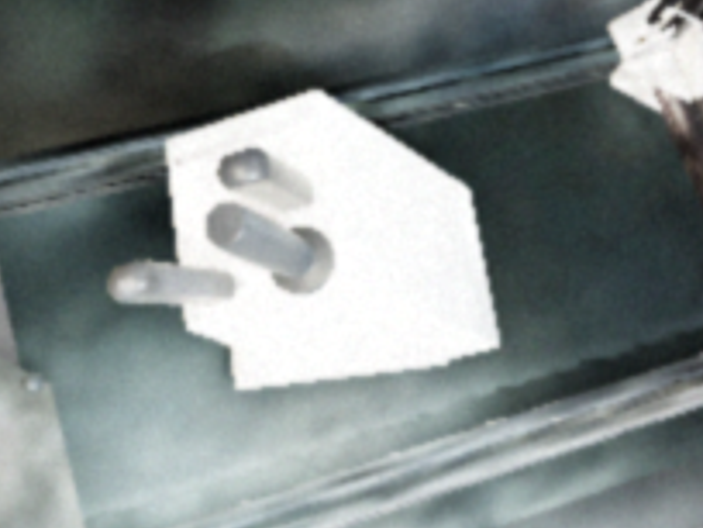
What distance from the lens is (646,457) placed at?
1.875 feet

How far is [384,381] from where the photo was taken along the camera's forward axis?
562 millimetres

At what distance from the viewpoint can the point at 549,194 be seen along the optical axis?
1.988 feet

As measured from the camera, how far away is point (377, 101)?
591 millimetres

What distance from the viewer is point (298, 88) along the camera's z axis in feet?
1.898

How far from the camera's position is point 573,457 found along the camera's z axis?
0.566 m

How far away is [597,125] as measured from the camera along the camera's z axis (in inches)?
24.52

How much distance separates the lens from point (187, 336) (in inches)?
21.80
